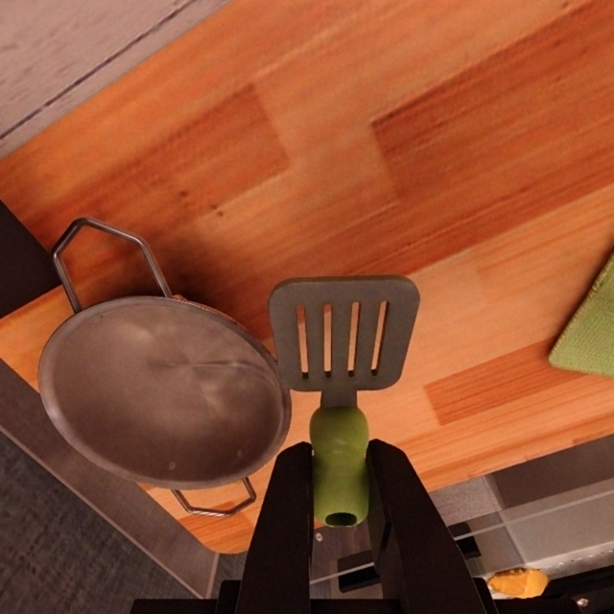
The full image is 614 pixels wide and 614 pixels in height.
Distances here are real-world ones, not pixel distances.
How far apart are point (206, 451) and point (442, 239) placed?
0.148 meters

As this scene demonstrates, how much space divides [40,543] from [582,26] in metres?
0.313

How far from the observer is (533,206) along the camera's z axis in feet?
0.427

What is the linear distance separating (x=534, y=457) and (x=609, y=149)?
0.162 meters

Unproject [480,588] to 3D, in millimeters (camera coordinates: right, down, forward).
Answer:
(39, 63, 75)

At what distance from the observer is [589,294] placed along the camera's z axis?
14.2 cm

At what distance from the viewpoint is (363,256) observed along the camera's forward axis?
13.9 cm

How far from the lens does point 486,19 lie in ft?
0.345

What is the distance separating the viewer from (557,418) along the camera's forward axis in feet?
0.586

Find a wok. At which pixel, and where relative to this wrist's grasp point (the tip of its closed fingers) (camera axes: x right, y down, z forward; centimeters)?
[118, 407], offset (-10.1, -0.4, 4.6)

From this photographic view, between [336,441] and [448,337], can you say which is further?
[448,337]

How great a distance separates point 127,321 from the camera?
0.144 meters

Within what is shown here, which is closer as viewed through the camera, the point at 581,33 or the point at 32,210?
the point at 581,33

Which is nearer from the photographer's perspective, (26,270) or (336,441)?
(336,441)

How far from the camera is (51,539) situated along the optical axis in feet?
0.568

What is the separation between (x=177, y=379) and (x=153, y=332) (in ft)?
0.091

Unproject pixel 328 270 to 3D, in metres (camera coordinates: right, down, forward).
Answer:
(0.009, -0.016, 0.141)

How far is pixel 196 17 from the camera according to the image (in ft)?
0.332
